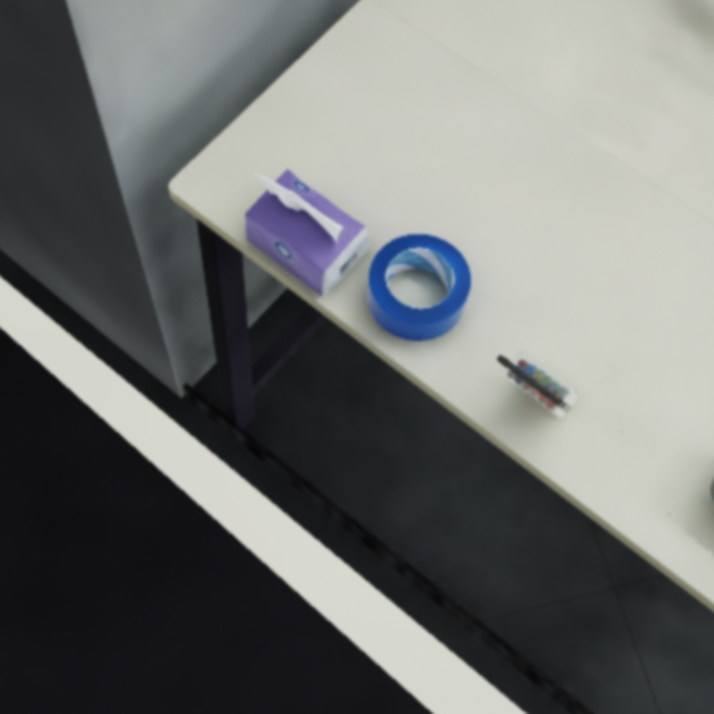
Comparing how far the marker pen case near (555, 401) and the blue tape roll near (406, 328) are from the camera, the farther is the blue tape roll.
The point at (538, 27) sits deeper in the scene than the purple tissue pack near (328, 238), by 0.22 m.
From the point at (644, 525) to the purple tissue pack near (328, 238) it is 0.48 m.
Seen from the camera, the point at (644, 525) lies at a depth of 1.27 m.
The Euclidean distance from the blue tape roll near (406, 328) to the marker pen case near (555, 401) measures 0.25 m.
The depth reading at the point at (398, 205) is 1.43 m.
